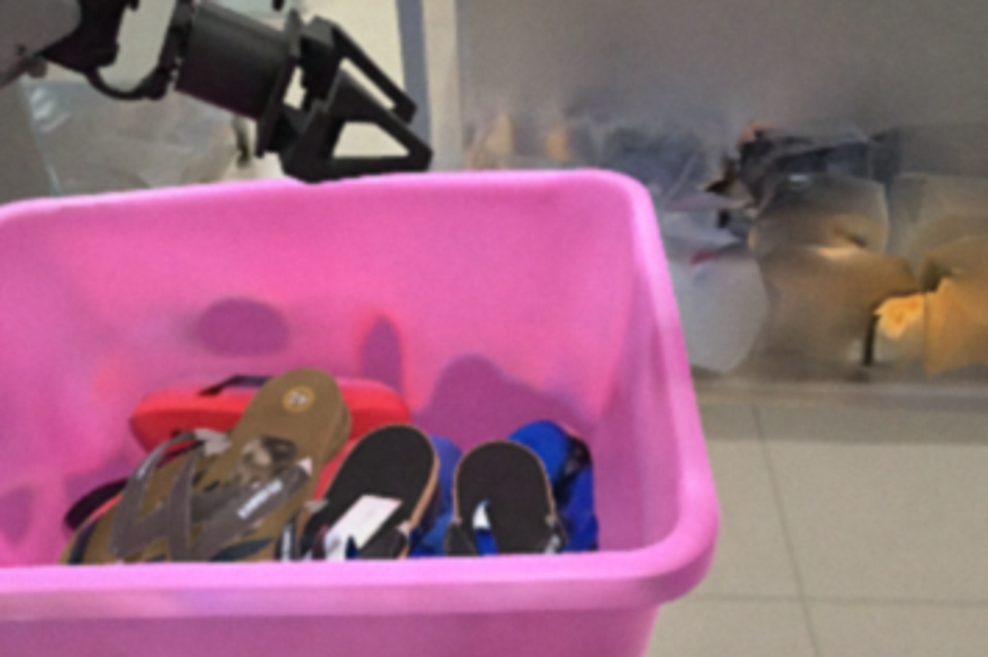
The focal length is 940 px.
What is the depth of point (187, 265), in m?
0.78
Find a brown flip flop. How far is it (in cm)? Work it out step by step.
Location: (307, 416)
Endpoints: (194, 451), (308, 502)
Size in the image = sqrt((308 - 194)**2 + (502 - 451)**2) = 125 px
Physical size ~ 9.8 cm
Distance from the camera = focal length * physical size / size in the image = 940 * 9.8 / 125 = 73.7 cm
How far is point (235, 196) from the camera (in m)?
0.74
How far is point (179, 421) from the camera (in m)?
0.83
